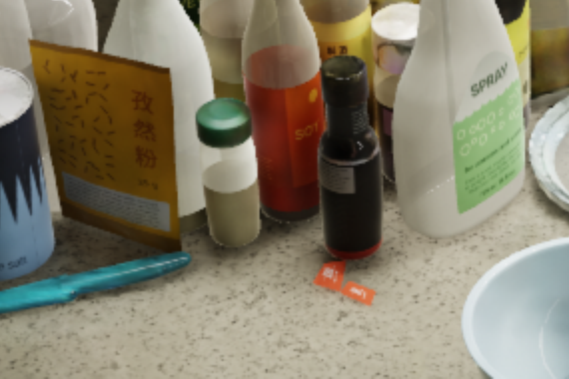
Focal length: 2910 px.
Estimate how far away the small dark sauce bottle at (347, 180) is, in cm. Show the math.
Actual size: about 4.7 cm
Opposite edges: (319, 182), (383, 178)
Size in the image = sqrt((383 - 319)^2 + (182 - 178)^2) = 64 px
Depth = focal length * actual size / size in the image = 2910 * 4.7 / 64 = 213.7 cm
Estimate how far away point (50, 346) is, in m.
2.104
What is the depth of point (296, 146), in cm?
215.9
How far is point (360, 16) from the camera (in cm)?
217.1
